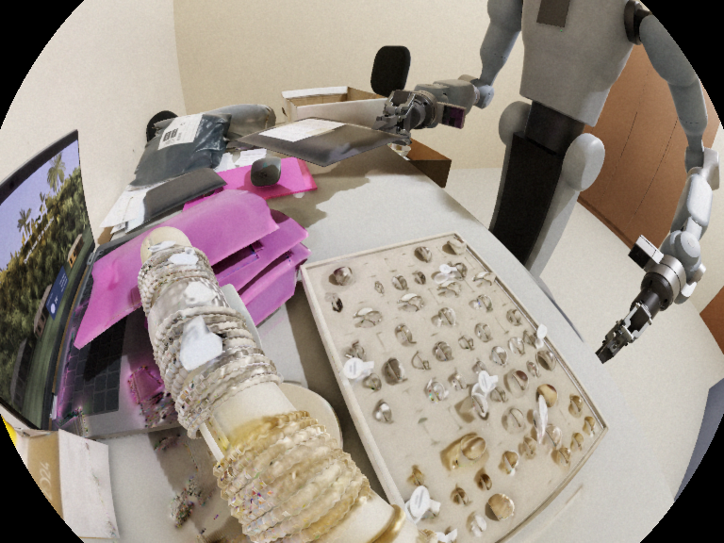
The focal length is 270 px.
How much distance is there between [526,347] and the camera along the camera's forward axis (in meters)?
0.204

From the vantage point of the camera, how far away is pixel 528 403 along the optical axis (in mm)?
167

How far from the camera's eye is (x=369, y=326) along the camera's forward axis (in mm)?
217

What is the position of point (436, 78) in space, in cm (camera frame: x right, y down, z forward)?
(55.6, -144.8, 159.8)

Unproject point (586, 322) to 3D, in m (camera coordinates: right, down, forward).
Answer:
(1.271, 0.290, 1.121)

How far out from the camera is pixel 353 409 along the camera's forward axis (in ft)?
0.541

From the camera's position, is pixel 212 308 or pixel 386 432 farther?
pixel 386 432

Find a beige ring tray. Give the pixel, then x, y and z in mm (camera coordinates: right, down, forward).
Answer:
(455, 326), at (81, 48, 220)

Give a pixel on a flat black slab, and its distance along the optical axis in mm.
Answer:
[151,209], 362 mm

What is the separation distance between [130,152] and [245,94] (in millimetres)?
1057

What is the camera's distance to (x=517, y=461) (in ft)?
0.428

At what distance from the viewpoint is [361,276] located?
0.843 ft

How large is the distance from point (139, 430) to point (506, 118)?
2.796ft

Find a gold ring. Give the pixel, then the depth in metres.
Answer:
(503, 505), 0.108 metres

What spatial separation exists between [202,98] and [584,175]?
1.818 metres

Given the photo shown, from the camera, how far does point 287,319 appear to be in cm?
24.9

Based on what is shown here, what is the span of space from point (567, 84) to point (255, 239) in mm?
612

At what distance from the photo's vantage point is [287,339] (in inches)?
9.18

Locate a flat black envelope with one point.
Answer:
[300,135]

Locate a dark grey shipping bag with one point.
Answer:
(189, 137)

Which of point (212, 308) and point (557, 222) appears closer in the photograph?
point (212, 308)

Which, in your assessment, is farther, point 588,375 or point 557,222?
point 557,222
